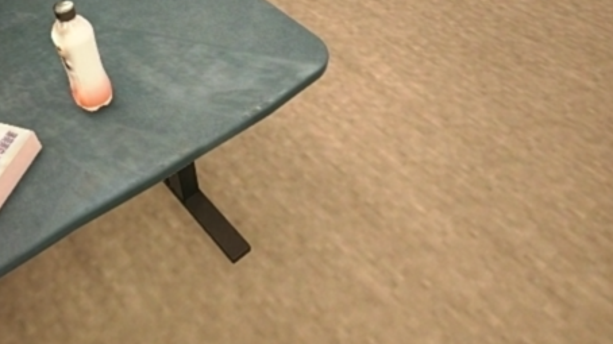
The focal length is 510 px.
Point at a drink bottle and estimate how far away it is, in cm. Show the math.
Pixel: (88, 82)
Endpoints: (66, 68), (99, 57)
Apparent span = √((99 - 66)² + (68 - 57)²) = 35 px
Real span ≈ 5.5 cm
Depth = focal length × real span / apparent span = 510 × 5.5 / 35 = 80.1 cm
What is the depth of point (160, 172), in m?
0.821
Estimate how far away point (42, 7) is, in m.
1.103
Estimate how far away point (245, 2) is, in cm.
109.8
